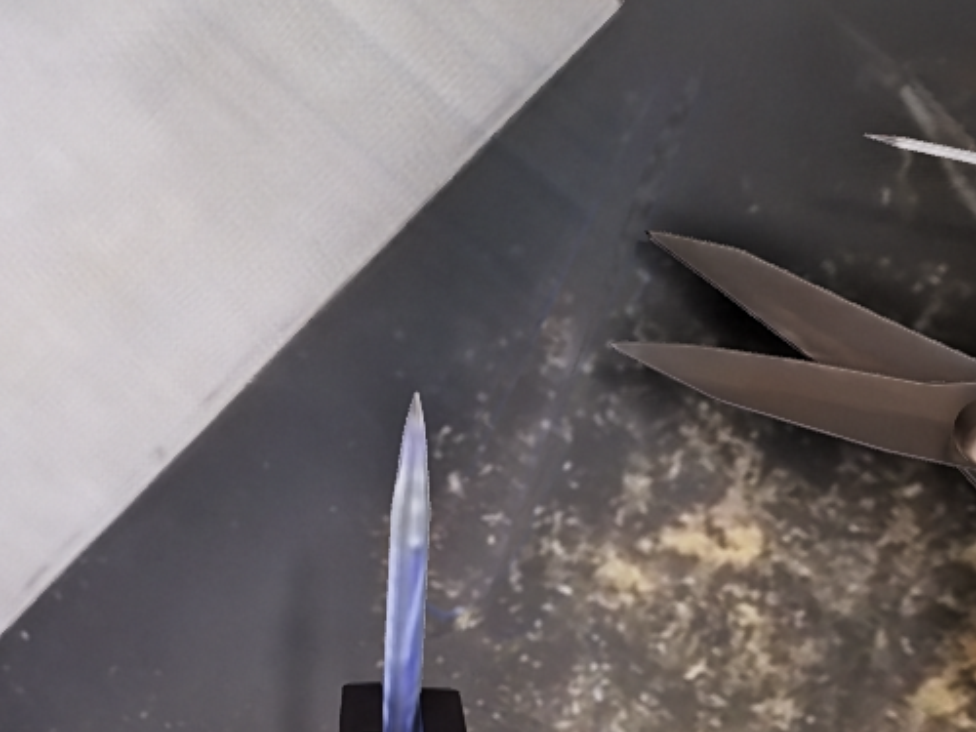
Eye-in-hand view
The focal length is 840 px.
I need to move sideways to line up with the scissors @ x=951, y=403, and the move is 0.121 meters right.
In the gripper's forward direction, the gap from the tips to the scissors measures 0.029 meters.
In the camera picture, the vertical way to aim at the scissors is up.
